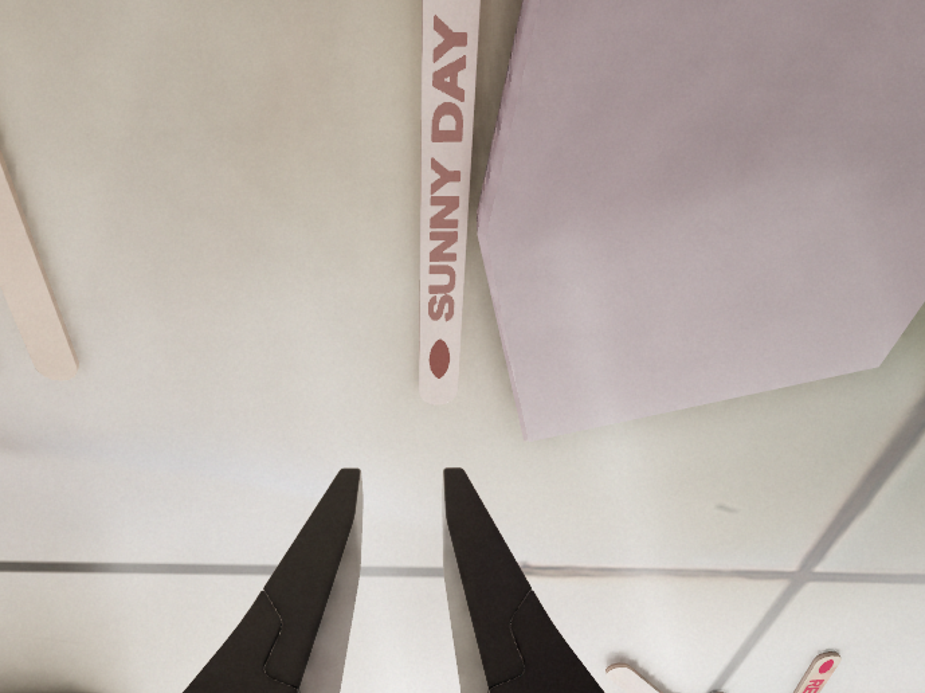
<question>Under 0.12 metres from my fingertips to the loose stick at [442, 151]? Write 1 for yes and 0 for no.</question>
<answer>1</answer>
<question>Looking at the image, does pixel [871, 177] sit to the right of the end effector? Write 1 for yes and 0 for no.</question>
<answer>1</answer>
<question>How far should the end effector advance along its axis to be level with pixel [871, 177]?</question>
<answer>About 3.0 centimetres along the axis.</answer>
